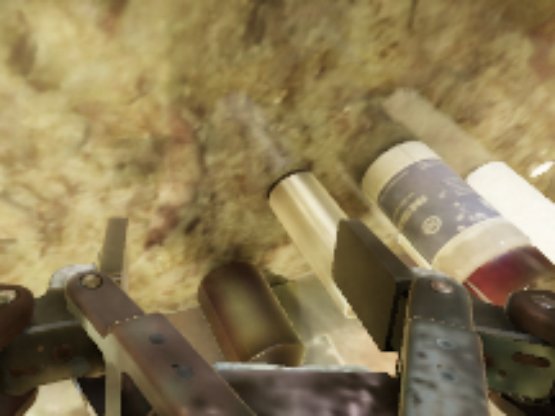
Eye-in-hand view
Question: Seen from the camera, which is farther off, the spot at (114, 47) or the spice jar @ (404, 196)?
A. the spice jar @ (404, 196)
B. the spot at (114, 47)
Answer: A. the spice jar @ (404, 196)

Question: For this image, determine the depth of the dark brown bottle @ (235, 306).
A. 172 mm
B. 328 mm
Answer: B. 328 mm

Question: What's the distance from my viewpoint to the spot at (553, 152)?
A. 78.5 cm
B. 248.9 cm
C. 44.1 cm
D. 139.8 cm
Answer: C. 44.1 cm

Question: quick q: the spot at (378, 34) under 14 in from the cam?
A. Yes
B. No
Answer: A. Yes

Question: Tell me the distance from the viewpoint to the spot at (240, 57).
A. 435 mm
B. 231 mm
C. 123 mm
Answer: B. 231 mm

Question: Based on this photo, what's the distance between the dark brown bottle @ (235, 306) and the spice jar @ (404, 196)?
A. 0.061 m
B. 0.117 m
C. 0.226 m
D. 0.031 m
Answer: B. 0.117 m

